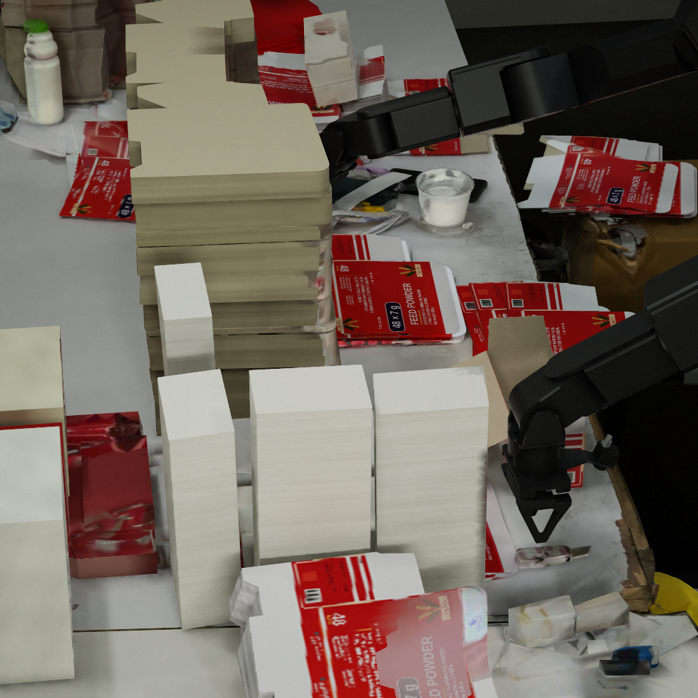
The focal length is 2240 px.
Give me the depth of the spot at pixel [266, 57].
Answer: Approx. 397 centimeters.
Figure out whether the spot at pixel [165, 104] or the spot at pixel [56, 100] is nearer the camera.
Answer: The spot at pixel [165, 104].
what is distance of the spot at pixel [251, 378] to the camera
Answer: Approx. 263 centimeters.
